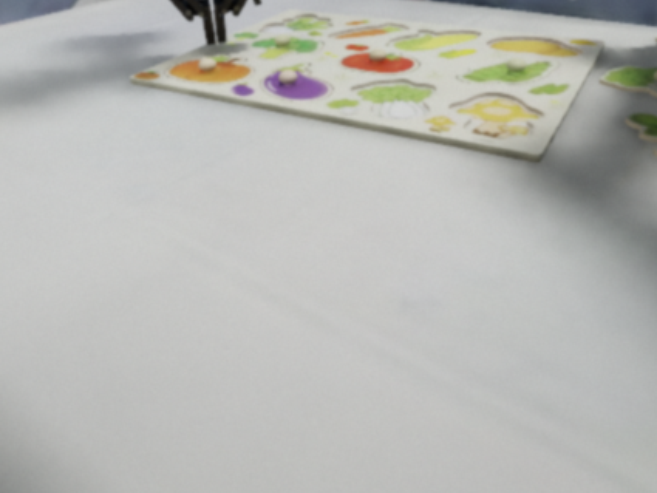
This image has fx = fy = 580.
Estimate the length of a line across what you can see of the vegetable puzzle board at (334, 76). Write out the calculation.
Actual span ≈ 30.0 cm
Edges: (167, 60), (574, 101)
Span in the image = √((574 - 167)² + (101 - 60)²) = 409 px
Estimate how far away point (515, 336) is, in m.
0.20
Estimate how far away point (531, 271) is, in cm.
22.6
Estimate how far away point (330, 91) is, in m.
0.39
